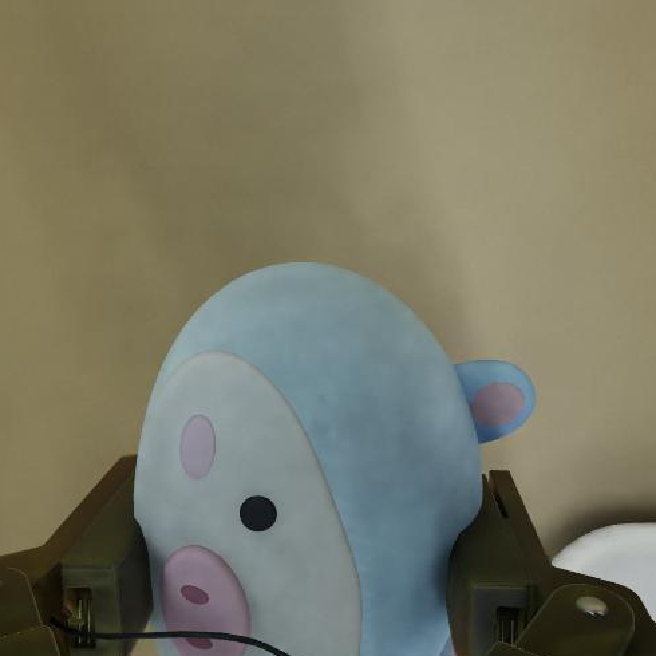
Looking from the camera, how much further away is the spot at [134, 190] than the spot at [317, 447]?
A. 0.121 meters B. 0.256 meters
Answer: A
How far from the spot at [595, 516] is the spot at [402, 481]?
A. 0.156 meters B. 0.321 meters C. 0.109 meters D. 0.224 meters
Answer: A
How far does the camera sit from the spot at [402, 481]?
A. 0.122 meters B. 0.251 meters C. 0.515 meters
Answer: A
